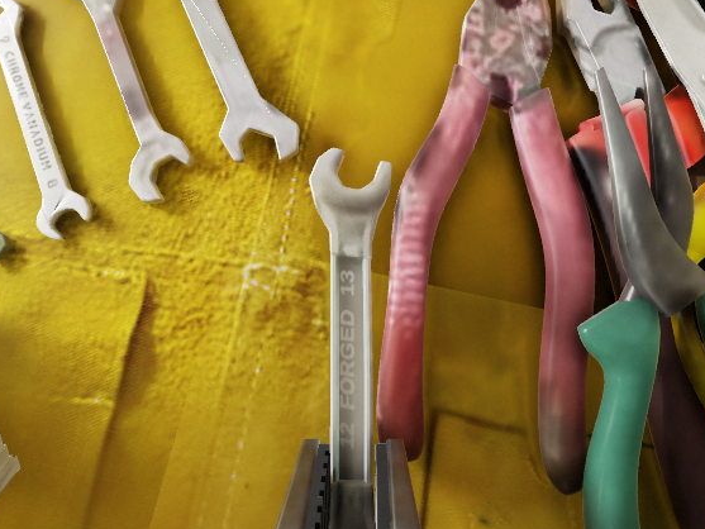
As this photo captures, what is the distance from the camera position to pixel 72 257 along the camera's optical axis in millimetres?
168

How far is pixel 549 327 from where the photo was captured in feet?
0.483

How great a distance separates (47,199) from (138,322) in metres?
0.061

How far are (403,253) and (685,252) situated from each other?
9.0 cm

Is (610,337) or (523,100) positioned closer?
(610,337)

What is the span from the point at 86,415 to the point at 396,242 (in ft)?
0.419

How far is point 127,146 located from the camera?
0.573 ft

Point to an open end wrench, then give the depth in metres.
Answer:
(155, 144), 0.169 metres

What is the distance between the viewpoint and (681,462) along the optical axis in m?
0.136

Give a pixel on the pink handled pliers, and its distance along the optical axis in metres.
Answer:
(499, 48), 0.166 metres

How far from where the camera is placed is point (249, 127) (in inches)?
6.57

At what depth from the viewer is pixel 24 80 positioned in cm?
17.5

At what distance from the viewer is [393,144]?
0.563 ft

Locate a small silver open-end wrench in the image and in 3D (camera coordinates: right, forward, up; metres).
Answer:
(44, 148), at (-0.123, 0.171, 0.048)

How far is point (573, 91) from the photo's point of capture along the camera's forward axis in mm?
173

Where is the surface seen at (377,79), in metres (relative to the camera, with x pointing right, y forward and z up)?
(0.012, 0.177, 0.082)

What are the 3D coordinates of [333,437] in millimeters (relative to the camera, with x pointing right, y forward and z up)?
(-5, 125, -49)

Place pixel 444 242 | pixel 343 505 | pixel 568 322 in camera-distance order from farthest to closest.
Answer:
pixel 444 242, pixel 568 322, pixel 343 505

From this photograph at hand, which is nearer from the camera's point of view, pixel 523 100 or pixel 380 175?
pixel 380 175

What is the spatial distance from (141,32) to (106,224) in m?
0.089
